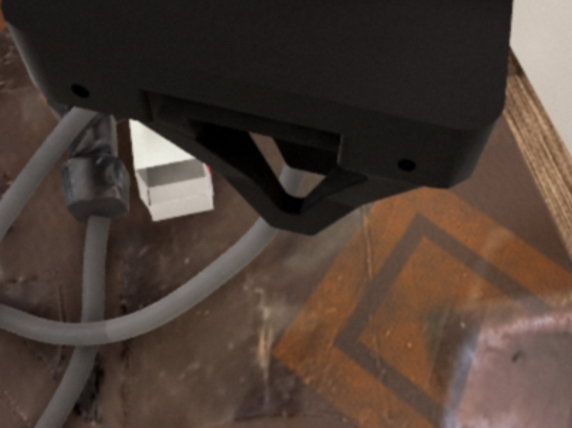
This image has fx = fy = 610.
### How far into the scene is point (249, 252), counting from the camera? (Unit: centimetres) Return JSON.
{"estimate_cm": 21.9}

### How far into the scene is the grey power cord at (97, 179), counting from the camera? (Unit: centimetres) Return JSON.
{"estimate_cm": 26.6}

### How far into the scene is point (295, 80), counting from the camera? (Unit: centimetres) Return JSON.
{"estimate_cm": 7.5}

